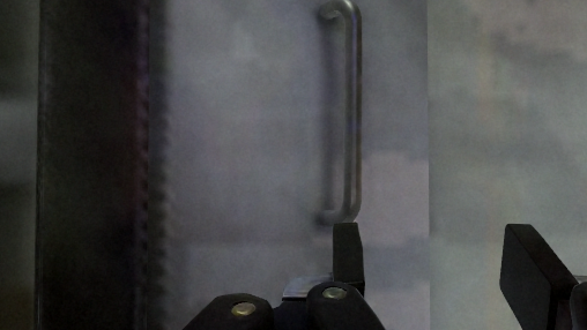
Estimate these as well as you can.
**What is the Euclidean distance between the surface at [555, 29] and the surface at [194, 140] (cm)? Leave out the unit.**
29.1

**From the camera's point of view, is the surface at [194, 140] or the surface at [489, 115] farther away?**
surface at [489, 115]

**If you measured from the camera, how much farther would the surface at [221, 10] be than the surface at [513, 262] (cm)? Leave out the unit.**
10.9

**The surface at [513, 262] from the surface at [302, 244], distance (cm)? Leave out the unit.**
13.9

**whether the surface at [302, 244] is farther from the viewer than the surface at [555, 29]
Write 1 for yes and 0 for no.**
0

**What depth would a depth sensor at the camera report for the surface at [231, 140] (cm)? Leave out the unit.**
26.3

